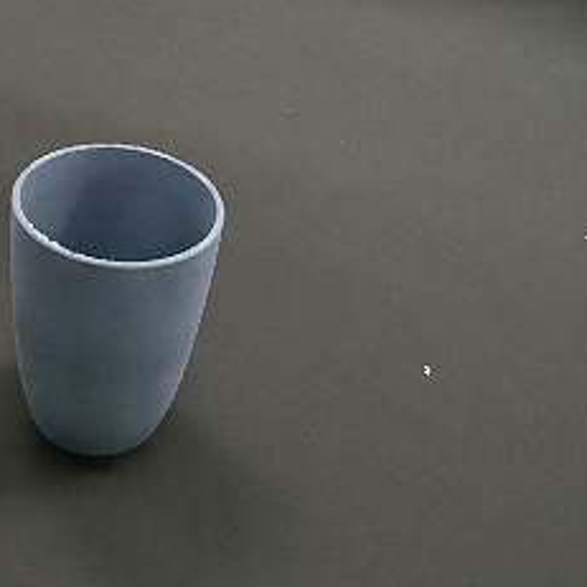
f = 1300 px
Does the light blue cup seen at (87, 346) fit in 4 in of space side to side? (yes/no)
yes
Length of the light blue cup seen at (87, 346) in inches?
4.7
